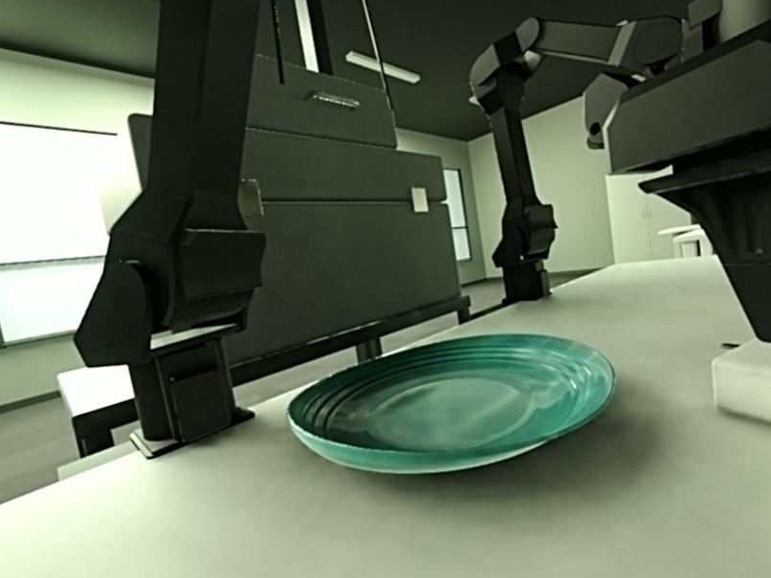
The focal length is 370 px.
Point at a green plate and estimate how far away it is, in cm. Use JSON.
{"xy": [358, 425], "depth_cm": 21.5}
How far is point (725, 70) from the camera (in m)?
0.102
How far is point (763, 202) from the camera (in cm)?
13.0
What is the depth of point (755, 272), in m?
0.137
